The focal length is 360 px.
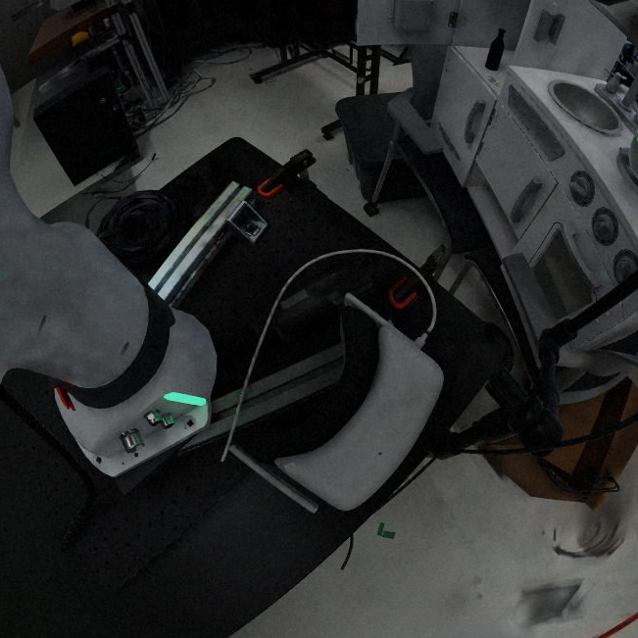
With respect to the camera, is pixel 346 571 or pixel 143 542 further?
pixel 346 571

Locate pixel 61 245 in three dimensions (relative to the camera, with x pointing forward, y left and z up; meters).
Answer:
(0.149, 0.131, 0.035)

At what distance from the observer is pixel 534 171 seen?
0.550 metres

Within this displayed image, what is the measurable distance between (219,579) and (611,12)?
2.598 feet

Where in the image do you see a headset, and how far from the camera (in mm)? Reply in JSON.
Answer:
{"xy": [380, 354], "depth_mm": 330}

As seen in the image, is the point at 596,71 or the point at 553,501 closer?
the point at 596,71

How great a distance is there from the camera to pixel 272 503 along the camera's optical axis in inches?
15.64

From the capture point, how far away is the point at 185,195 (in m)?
0.566

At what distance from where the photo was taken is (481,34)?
63.8 centimetres

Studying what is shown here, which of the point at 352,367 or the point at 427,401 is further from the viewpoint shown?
the point at 352,367

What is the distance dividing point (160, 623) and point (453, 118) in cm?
117.8

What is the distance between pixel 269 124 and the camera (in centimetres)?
165.9

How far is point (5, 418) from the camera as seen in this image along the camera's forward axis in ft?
1.422

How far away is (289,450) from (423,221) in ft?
4.261

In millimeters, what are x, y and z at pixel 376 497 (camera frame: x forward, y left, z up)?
(396, -68, -214)

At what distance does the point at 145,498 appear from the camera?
1.270 feet

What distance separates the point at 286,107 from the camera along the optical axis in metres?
1.711

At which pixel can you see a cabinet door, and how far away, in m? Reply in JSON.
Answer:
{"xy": [469, 125], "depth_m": 0.690}

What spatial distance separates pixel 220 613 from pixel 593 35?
1147 mm
